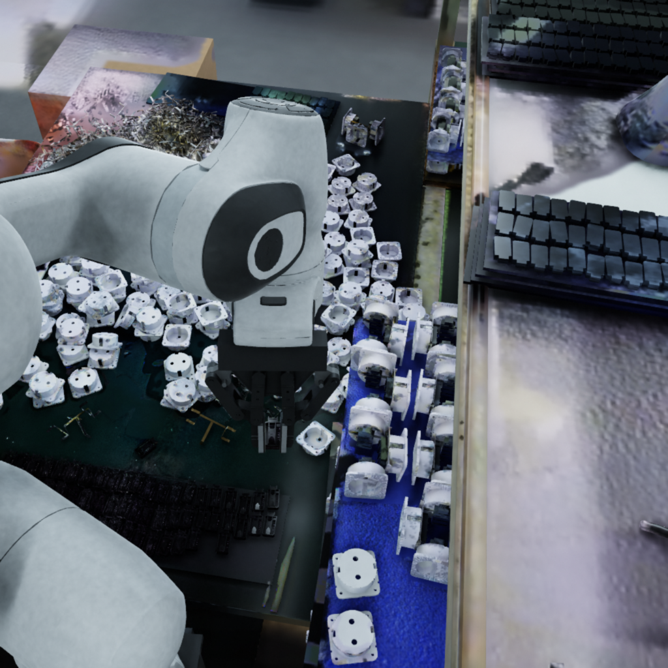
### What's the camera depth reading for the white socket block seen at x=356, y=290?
Approximately 1.33 meters.

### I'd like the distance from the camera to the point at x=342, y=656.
Approximately 0.72 meters.

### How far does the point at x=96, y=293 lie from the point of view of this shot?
Approximately 1.28 meters.

